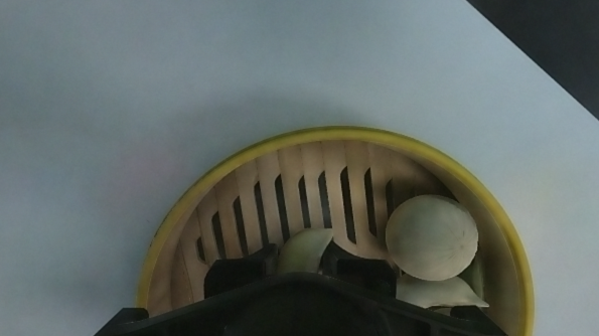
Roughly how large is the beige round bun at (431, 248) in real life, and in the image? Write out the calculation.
Real size ≈ 4.7 cm
Edge pixels: (431, 195), (431, 280)
Size in pixels = 280 − 195 = 85 px
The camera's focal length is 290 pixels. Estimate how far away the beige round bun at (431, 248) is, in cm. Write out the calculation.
Depth = focal length × real size ÷ size in pixels = 290 × 4.7 ÷ 85 = 16.0 cm
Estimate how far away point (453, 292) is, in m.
0.17
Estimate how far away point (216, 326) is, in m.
0.10
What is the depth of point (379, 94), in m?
0.20
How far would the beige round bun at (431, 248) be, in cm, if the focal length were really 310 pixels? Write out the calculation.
Depth = focal length × real size ÷ size in pixels = 310 × 4.7 ÷ 85 = 17.1 cm
